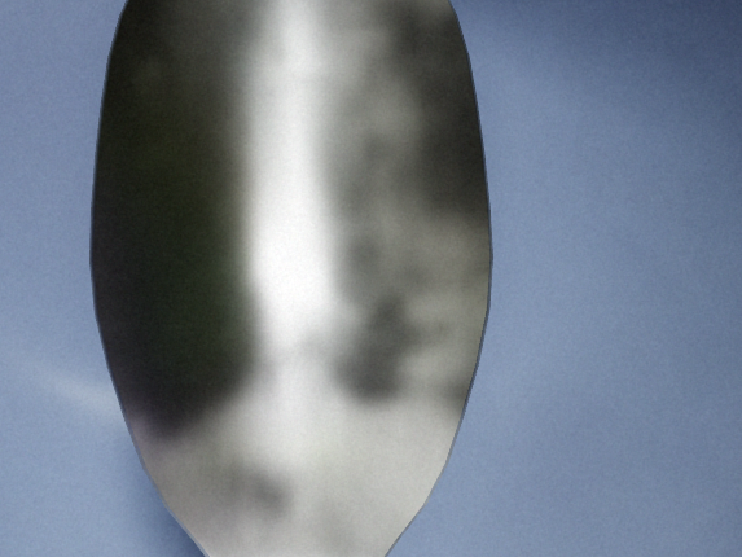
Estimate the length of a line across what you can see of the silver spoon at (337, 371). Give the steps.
Actual size ≈ 2.8 cm
Endpoints: (108, 371), (476, 371)
Size in the image = 476 - 108 = 368 px
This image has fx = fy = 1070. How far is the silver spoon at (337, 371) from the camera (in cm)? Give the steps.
Depth = focal length * actual size / size in the image = 1070 * 2.8 / 368 = 8.1 cm
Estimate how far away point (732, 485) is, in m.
0.117
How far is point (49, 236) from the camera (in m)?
0.161
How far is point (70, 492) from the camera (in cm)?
15.9
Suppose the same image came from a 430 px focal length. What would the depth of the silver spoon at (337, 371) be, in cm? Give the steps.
Depth = focal length * actual size / size in the image = 430 * 2.8 / 368 = 3.3 cm
